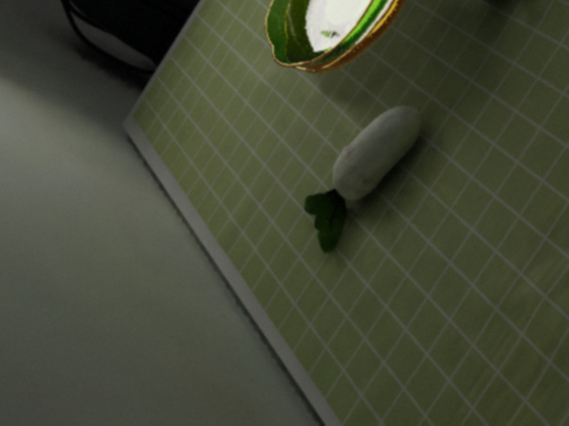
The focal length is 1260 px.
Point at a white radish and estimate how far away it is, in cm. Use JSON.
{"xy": [388, 145], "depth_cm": 132.7}
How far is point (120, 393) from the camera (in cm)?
106.2
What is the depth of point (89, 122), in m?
1.968
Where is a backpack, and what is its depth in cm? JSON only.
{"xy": [114, 3], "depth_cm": 238.6}
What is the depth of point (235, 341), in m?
1.380
